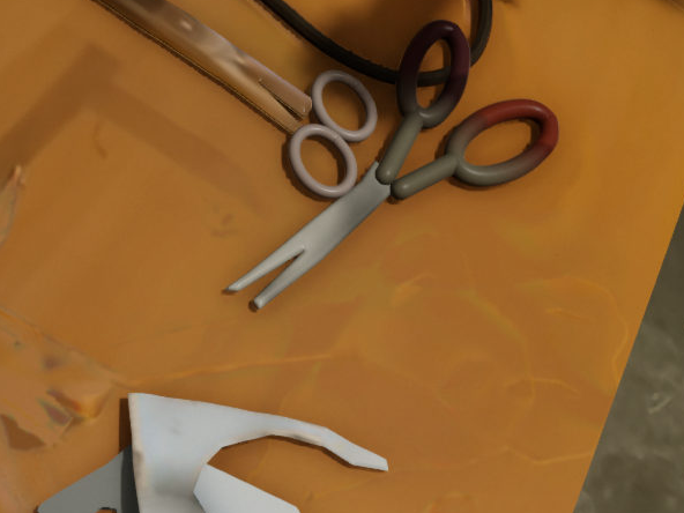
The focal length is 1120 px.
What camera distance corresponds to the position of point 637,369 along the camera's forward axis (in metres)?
1.482

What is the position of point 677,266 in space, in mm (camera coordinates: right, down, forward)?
(482, 14, 1597)

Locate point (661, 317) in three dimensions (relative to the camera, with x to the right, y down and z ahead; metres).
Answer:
(0.442, 0.084, 1.540)

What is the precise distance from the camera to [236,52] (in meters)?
0.490

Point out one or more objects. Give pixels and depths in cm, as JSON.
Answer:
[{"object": "long slender scissors", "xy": [190, 45], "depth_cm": 48.3}, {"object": "curved white scrap", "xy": [181, 432], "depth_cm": 39.6}]

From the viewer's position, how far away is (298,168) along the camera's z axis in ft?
1.541

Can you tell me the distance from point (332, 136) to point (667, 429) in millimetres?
1093

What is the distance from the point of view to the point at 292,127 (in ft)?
1.580

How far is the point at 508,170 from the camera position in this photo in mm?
505

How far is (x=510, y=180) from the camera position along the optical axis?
0.509 metres

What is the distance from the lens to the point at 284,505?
0.395 metres

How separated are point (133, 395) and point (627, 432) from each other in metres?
1.133

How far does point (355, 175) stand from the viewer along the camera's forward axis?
47.9 cm
